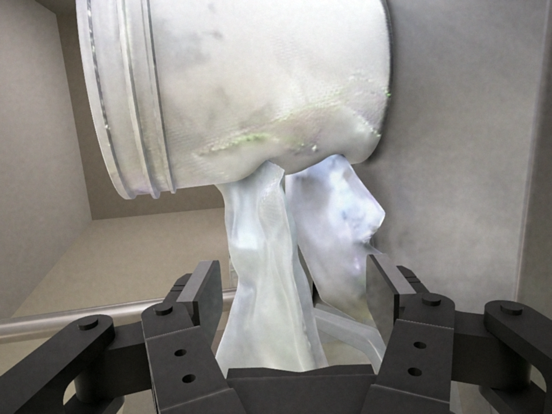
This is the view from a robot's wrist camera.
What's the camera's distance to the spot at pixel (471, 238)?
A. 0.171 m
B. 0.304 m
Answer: A.
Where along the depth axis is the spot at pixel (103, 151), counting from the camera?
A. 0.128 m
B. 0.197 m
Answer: B.
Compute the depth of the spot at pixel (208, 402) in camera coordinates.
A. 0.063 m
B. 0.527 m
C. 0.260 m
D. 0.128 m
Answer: A.
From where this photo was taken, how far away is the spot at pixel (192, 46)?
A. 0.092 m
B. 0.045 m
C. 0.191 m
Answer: C.
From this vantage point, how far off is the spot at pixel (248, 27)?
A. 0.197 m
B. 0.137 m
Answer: A.
